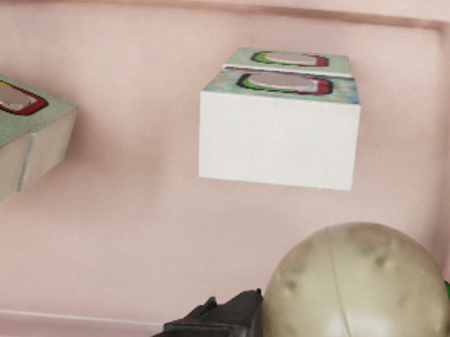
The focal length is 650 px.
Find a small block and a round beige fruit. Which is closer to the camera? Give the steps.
Small block: pixel (271, 111), depth: about 14.7 cm
Round beige fruit: pixel (338, 286), depth: about 12.4 cm
Compare the depths: 12.4 < 14.7
Closer to the camera: round beige fruit
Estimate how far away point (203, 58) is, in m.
0.216
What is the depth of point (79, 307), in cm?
25.4
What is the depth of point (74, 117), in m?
0.221
